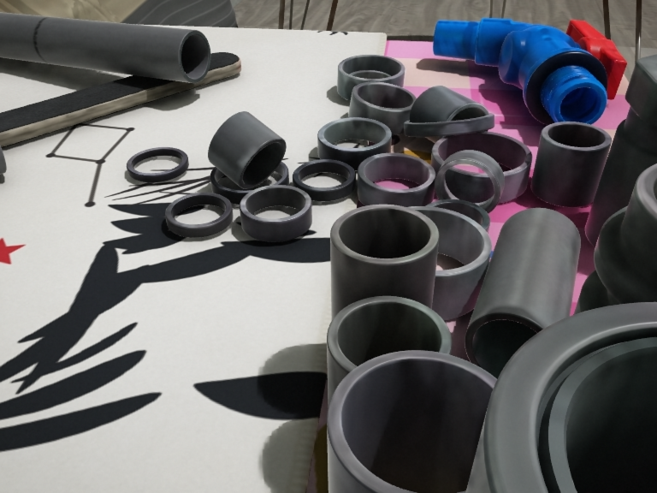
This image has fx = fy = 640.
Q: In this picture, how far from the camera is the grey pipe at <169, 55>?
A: 263mm.
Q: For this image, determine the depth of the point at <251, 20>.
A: 1429mm.
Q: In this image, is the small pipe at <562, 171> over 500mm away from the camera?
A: No.
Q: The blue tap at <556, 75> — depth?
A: 244mm.
